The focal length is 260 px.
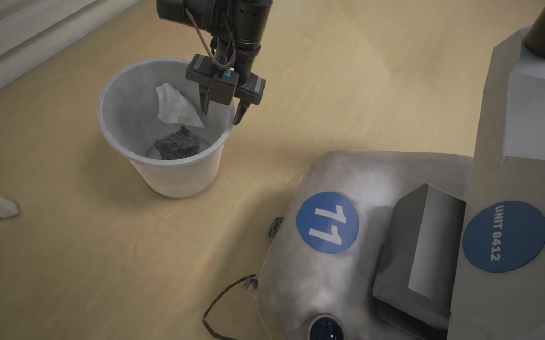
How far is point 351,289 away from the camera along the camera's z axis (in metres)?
0.361

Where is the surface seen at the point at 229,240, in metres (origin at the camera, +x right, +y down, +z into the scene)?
(-0.102, 0.166, 0.620)

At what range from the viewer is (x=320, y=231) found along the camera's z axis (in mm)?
390

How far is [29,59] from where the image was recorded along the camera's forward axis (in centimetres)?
68.5

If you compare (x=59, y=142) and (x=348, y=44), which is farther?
(x=348, y=44)

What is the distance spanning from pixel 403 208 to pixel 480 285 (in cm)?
14.0

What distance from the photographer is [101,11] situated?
78.7cm

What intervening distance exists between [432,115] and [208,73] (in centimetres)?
86.0

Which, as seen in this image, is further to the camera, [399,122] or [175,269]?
[399,122]

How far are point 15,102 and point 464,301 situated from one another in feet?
3.174

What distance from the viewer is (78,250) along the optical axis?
0.553 m

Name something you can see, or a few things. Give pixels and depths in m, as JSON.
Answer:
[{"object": "white wrapper", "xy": [181, 108], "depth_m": 0.567}]

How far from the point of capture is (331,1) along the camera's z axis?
109.1 cm

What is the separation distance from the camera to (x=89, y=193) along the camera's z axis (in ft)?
1.982

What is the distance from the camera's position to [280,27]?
0.963 m

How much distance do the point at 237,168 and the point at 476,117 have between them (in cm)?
90.2

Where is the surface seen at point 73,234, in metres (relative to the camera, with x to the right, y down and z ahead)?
(-0.426, 0.138, 0.564)

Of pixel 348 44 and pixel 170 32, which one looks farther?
pixel 348 44
